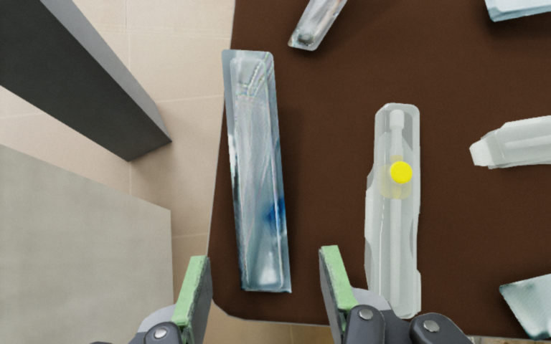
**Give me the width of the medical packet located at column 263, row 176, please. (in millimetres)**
about 27 mm

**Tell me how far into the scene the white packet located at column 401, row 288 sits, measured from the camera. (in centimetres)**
about 17.0 cm

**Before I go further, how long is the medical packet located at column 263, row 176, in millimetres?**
about 124 mm

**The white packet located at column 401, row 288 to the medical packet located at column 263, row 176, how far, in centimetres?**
about 9.1 cm

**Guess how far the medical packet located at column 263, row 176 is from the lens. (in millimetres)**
about 166 mm

